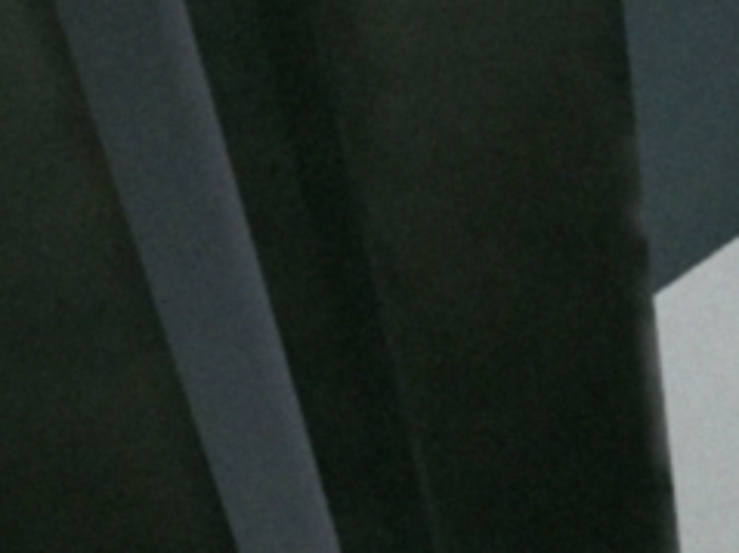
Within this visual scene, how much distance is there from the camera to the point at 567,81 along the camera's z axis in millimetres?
126

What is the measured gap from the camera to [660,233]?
0.939ft

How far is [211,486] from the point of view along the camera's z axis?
0.138 meters

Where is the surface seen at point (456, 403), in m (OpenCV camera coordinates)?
(0.003, 0.005, 0.140)

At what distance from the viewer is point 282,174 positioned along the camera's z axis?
139mm

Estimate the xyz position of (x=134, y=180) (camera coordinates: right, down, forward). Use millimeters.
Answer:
(-8, -3, 123)

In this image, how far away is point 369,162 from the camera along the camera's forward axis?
0.411 ft

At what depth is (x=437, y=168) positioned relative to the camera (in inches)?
4.98

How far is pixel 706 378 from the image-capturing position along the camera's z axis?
0.276 metres

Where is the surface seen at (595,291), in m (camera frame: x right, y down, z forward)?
(0.009, 0.001, 0.138)

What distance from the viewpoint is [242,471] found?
0.141 meters

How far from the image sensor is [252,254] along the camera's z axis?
0.427 feet
